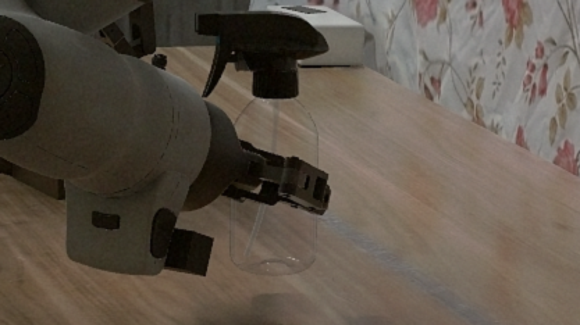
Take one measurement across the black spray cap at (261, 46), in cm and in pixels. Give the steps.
Actual size ≈ 6.0 cm
Opposite edges: (260, 98), (262, 11)
Size in the image = √((262 - 260)² + (98 - 11)²) = 87 px
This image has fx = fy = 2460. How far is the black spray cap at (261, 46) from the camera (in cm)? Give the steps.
Depth = focal length · actual size / size in the image = 2460 · 6.0 / 87 = 169.7 cm
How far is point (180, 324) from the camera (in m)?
1.647
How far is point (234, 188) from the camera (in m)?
1.620
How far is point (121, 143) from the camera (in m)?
1.465
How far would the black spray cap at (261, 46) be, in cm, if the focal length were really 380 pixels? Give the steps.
Depth = focal length · actual size / size in the image = 380 · 6.0 / 87 = 26.2 cm
